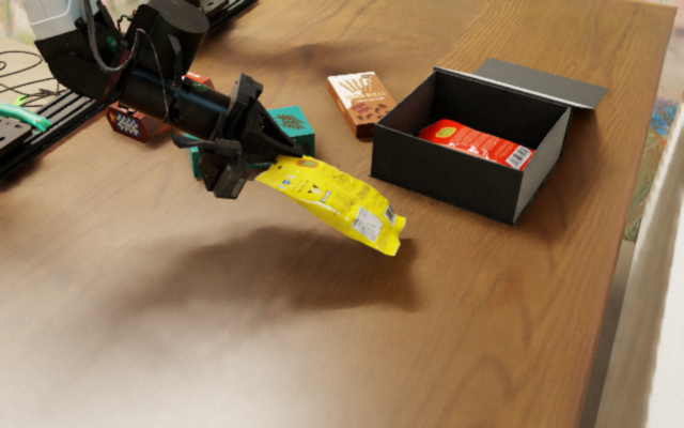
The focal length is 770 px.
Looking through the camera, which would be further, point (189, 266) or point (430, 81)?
point (430, 81)

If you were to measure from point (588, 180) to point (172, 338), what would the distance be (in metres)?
0.573

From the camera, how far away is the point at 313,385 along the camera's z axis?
71.7 centimetres

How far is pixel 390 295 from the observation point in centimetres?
81.8

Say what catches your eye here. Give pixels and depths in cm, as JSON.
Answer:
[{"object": "brown wafer roll box", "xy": [357, 106], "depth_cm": 109.6}, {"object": "yellow snack bag", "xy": [366, 212], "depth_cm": 82.6}, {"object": "dark container", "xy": [401, 161], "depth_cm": 95.4}]

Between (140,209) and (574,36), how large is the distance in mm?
849

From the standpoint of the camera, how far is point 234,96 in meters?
0.815

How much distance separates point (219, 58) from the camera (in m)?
1.259

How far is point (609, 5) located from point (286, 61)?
669mm

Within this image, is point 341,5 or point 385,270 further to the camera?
point 341,5

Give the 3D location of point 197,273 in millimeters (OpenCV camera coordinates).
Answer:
(-159, 65, 838)

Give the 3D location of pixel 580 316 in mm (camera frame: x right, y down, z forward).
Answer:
(250, 107, 801)

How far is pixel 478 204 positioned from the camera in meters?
0.928

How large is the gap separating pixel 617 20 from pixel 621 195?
583 mm

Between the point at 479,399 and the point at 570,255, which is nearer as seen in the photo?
the point at 479,399

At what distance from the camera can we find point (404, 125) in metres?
1.033

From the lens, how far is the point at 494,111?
1.055 meters

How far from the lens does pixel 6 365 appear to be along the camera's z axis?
72.7cm
